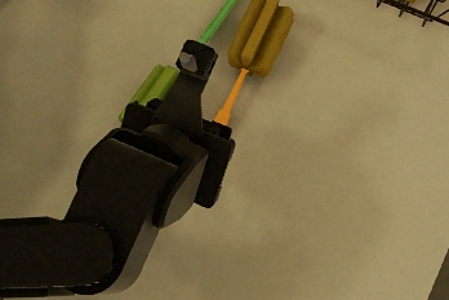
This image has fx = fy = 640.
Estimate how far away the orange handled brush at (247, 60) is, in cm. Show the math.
True span ~ 5.1 cm
Endpoints: (228, 51), (269, 70)
Span in pixels = sqrt((269 - 228)**2 + (70 - 51)**2) = 45 px
Distance from the camera = focal length * true span / span in pixels = 640 * 5.1 / 45 = 72.5 cm
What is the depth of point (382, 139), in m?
0.693
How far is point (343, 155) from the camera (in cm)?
69.0
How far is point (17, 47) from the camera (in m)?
0.817
